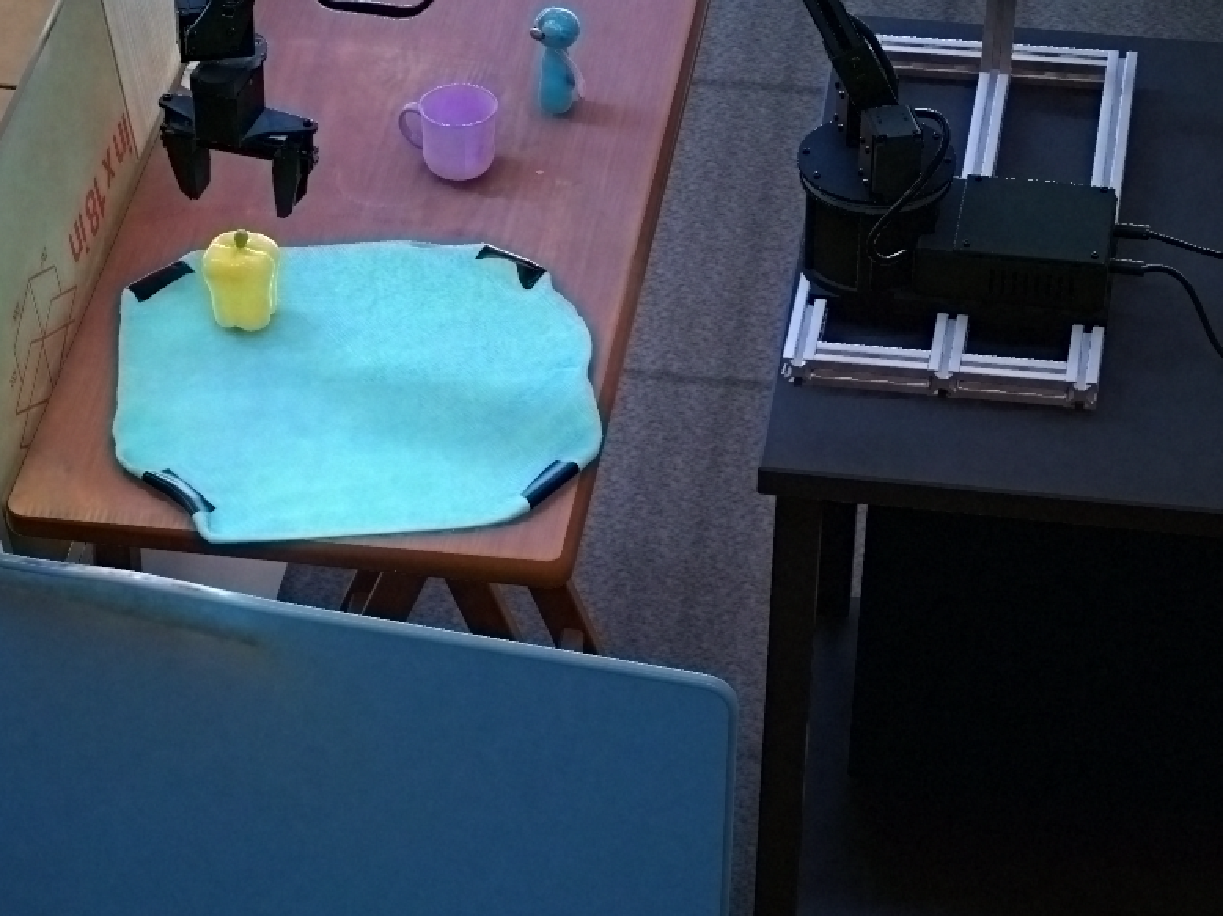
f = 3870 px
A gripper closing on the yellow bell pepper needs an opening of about 0.05 m.
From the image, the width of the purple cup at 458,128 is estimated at 0.06 m.
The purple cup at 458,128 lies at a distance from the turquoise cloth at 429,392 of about 0.23 m.
